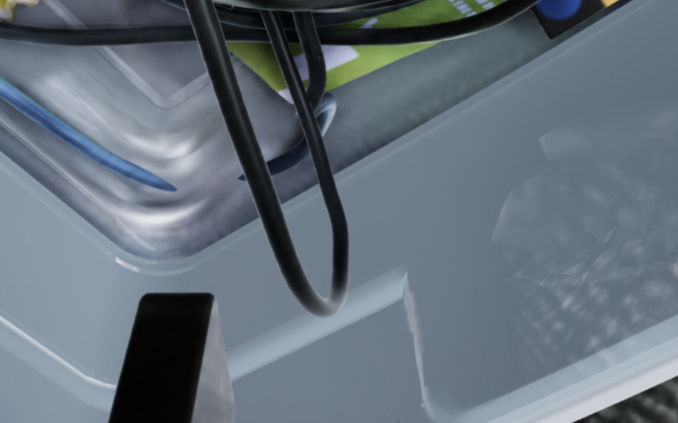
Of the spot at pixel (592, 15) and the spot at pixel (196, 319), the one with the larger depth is the spot at pixel (592, 15).
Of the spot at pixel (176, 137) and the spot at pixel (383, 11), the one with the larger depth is the spot at pixel (176, 137).
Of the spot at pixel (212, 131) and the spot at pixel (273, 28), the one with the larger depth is the spot at pixel (212, 131).
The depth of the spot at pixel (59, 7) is 34cm.
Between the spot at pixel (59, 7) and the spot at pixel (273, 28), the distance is 8cm.
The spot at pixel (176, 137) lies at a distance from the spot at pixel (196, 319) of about 28cm.
